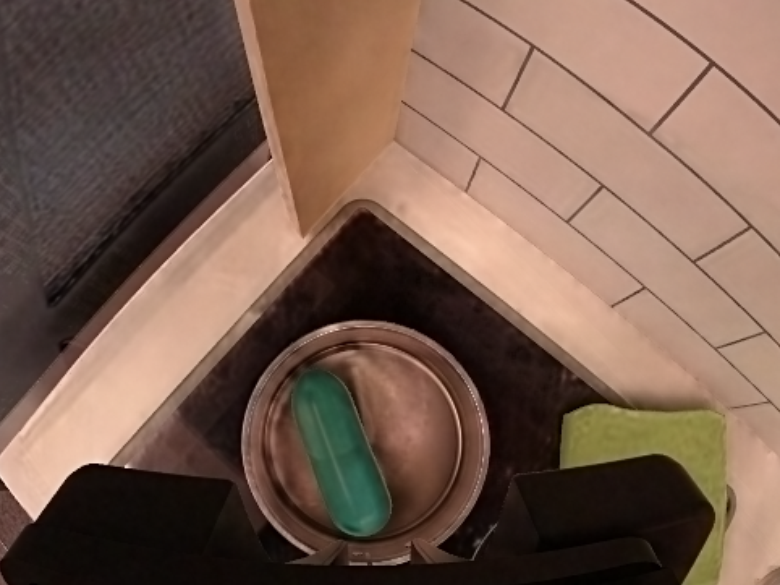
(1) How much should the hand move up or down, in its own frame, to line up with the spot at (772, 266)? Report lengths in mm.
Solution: 84 millimeters up relative to the gripper axis.
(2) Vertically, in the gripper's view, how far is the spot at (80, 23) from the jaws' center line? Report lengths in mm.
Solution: 175 millimeters up relative to the gripper axis.
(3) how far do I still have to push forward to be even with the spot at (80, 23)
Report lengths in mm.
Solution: 98 millimeters ahead.
